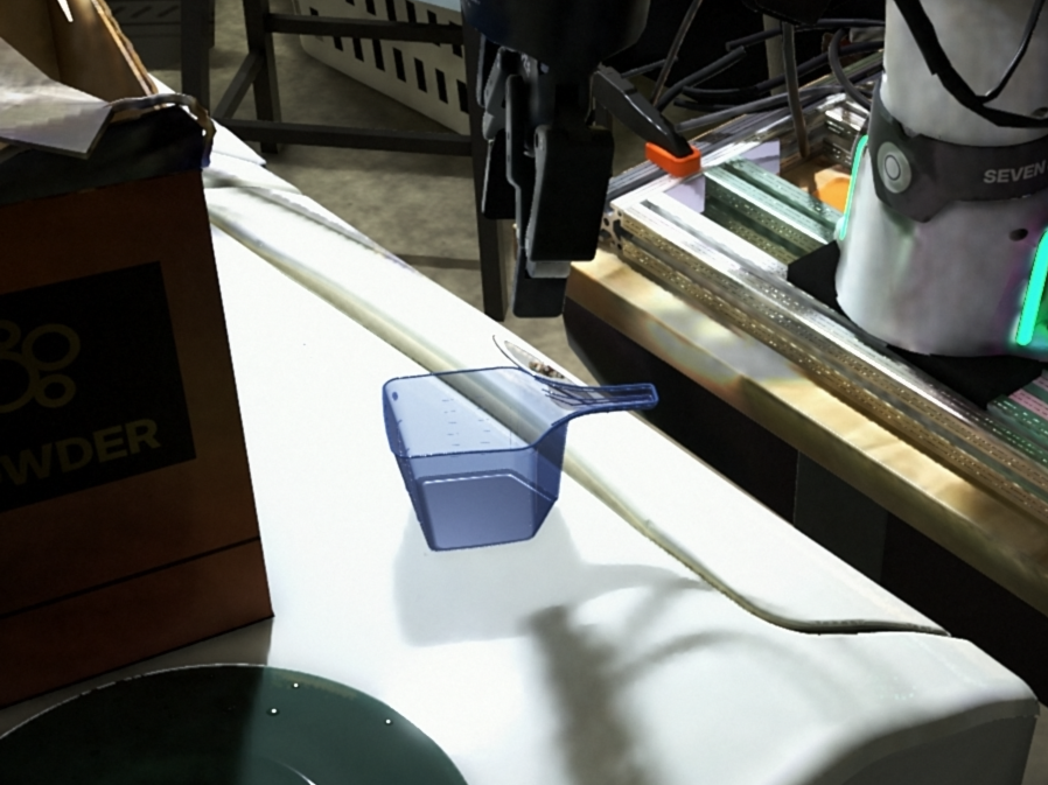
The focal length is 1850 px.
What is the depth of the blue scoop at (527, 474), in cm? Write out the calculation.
Physical size ~ 8.3 cm
Edges: (516, 366), (534, 537)
Apparent size = sqrt((534 - 516)**2 + (537 - 366)**2) = 172 px
Depth = focal length * physical size / apparent size = 1850 * 8.3 / 172 = 89.3 cm
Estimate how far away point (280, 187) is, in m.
1.265
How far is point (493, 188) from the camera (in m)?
0.839
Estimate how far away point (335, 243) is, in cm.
117.0
